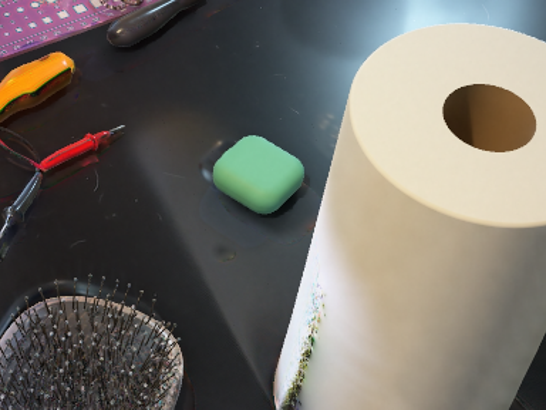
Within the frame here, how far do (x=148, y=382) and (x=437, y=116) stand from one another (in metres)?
0.239

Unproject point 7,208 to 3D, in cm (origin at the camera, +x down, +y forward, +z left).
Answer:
(0.2, 87.5, 15.5)

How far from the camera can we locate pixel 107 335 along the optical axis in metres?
0.814

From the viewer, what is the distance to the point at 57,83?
945mm

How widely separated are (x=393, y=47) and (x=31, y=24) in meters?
0.381

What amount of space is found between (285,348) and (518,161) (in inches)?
8.12

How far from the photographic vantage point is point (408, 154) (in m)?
0.640

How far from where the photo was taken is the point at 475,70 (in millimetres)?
679

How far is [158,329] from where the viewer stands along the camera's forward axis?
0.819 meters

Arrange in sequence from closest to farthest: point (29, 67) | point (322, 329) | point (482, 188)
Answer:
point (482, 188) < point (322, 329) < point (29, 67)

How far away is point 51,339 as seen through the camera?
0.807 meters

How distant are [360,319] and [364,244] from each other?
0.047 m

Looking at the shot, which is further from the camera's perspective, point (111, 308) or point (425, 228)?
point (111, 308)

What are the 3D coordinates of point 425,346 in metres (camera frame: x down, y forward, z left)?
(0.065, 0.686, -0.070)

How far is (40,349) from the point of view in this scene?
80.1 centimetres

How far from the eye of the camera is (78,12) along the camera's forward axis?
3.304 ft

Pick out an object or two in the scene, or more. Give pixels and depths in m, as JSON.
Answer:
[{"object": "screwdriver", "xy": [148, 16], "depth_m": 0.990}, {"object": "mint green earbud case", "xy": [265, 178], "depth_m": 0.903}, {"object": "paddle hairbrush", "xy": [100, 363], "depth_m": 0.779}, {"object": "yellow voltage tester", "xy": [26, 91], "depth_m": 0.931}]

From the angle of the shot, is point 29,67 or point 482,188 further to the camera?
point 29,67
